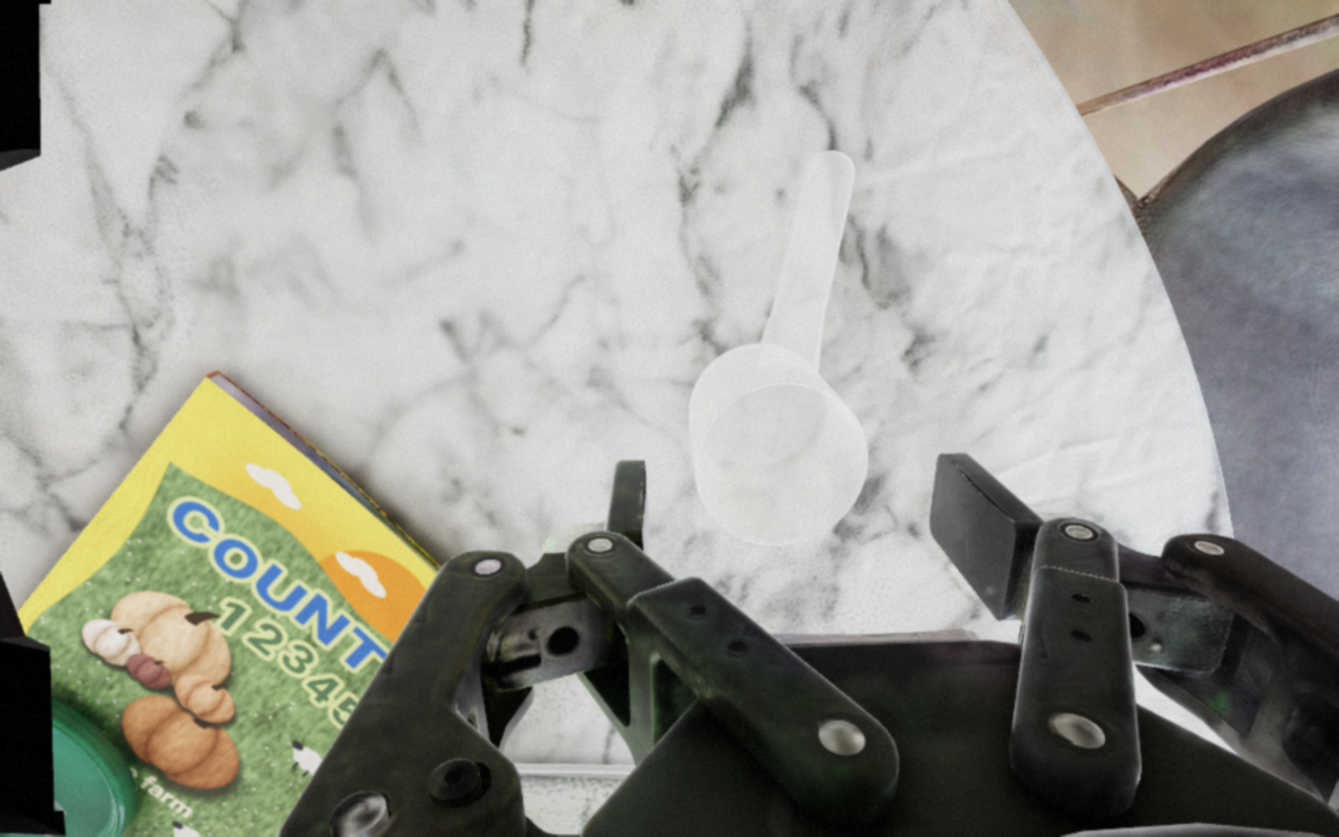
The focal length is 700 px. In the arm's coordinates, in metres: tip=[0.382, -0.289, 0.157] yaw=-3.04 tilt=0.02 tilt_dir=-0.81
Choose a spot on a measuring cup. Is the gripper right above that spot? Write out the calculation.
Measuring cup: at (776, 402)
Going straight down, the gripper lands at: (754, 405)
Gap right in the image ≈ 0.006 m
Gap up in the image ≈ 0.001 m
Image right, in the arm's axes = (cos(yaw), sin(yaw)) = (cos(-3.04), sin(-3.04)) = (-0.995, -0.101)
Image up, in the arm's axes = (-sin(yaw), cos(yaw)) = (0.101, -0.995)
Move = gap right × image right + gap up × image up = 0.006 × (-0.995, -0.101) + 0.001 × (0.101, -0.995) = (-0.006, -0.002) m
Goal = tip + move = (0.382, -0.289) + (-0.006, -0.002) = (0.376, -0.291) m
Length of the move = √((-0.006)² + (-0.002)²) = 0.006 m
Lined up (within 0.02 m)? 0.006 < 0.02, so yes
